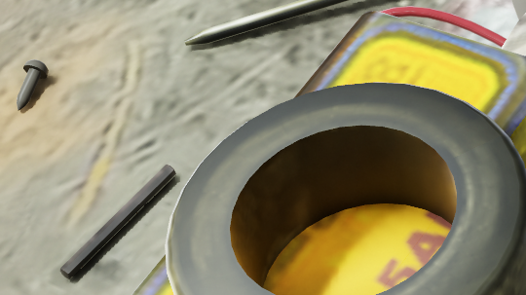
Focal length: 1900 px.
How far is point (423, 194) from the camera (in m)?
0.30
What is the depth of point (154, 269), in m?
0.31
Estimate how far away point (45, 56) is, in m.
0.56
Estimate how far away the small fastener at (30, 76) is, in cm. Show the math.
Actual size ≈ 1.3 cm
Edge pixels: (16, 98), (41, 61)
Size in pixels = √((41 − 16)² + (98 − 61)²) = 45 px
Distance from the camera = focal length × actual size ÷ size in pixels = 1900 × 1.3 ÷ 45 = 54.9 cm
